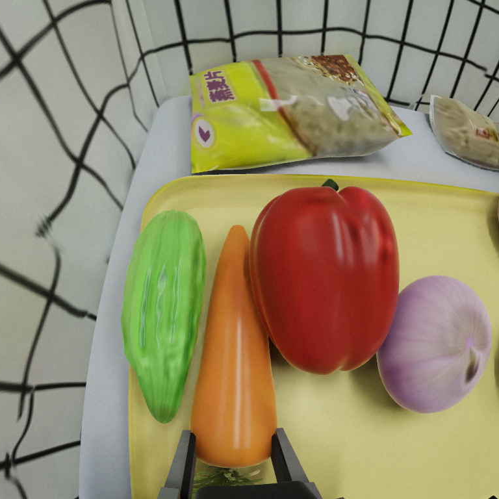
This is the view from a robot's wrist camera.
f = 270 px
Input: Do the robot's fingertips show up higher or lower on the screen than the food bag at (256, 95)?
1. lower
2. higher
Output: 1
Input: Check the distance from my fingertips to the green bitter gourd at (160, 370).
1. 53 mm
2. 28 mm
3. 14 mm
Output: 1
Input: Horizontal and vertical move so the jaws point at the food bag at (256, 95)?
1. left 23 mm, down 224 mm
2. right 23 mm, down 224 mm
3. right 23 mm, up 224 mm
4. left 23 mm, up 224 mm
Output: 3
